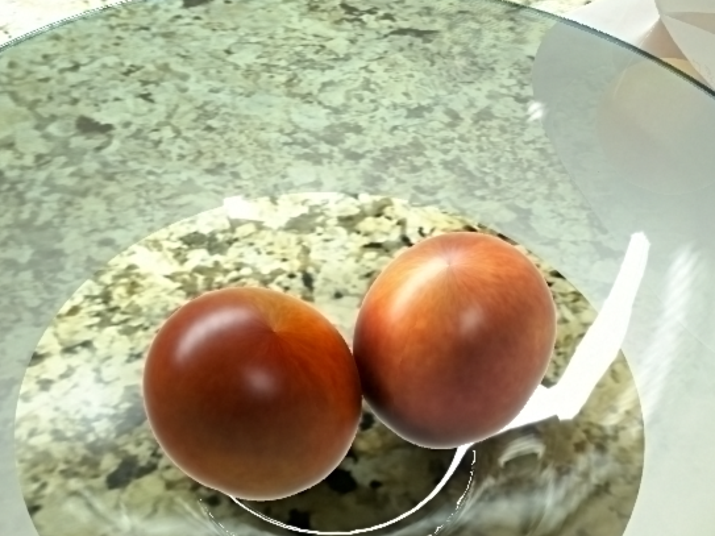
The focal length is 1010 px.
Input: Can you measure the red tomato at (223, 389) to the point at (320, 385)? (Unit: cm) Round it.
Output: The point at (320, 385) lies at a distance from the red tomato at (223, 389) of about 3 cm.
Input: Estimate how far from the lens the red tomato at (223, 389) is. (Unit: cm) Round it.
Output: The distance between the lens and the red tomato at (223, 389) is 29 cm.
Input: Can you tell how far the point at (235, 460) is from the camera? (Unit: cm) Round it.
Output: From where the picture was taken, the point at (235, 460) is about 29 cm away.
